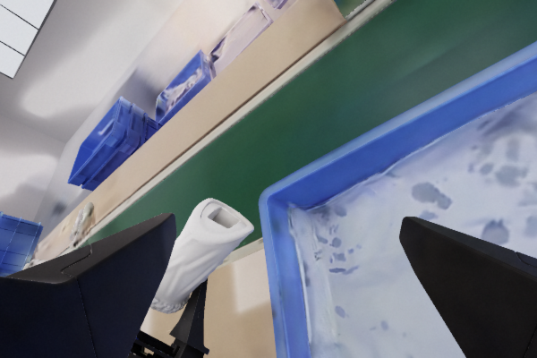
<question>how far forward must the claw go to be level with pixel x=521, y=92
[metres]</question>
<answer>Pixel x=521, y=92 is 0.25 m ahead.</answer>
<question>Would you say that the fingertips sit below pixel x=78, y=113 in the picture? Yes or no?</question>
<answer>Yes.</answer>
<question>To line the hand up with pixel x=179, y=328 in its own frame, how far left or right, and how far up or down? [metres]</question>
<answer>It's 0.10 m to the left and 0.20 m down.</answer>
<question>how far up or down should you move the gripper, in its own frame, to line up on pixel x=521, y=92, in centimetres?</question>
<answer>The up/down offset of pixel x=521, y=92 from the tool axis, in gripper coordinates, is 4 cm up.</answer>
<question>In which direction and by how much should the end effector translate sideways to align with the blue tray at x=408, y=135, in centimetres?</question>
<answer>Just about 18 cm to the right.</answer>
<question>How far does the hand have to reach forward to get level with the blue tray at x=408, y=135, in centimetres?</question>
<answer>It's 28 cm.</answer>
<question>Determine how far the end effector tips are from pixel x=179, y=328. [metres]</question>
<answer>Pixel x=179, y=328 is 0.26 m away.</answer>
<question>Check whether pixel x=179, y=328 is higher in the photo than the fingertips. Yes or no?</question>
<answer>No.</answer>
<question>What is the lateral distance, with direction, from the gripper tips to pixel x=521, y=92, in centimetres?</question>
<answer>29 cm to the right, approximately.</answer>
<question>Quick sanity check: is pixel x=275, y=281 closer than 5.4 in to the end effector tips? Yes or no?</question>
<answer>no</answer>
